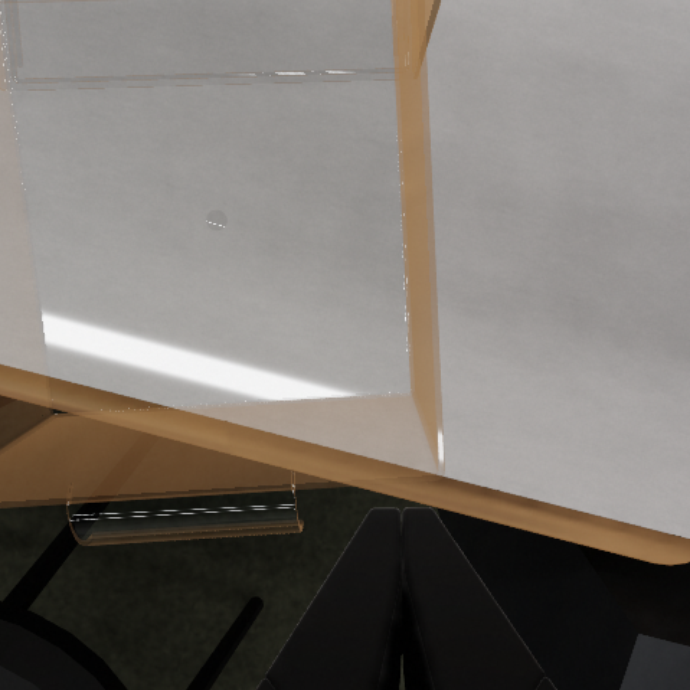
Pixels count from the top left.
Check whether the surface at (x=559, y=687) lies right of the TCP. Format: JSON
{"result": true}
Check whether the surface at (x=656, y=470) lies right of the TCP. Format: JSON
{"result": true}
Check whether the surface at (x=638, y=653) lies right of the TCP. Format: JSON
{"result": true}
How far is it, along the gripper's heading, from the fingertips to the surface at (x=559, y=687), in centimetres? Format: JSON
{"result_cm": 19.0}
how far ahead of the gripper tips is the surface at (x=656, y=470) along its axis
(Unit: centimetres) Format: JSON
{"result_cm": 17.8}
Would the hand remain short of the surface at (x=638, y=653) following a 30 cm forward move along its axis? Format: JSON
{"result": false}
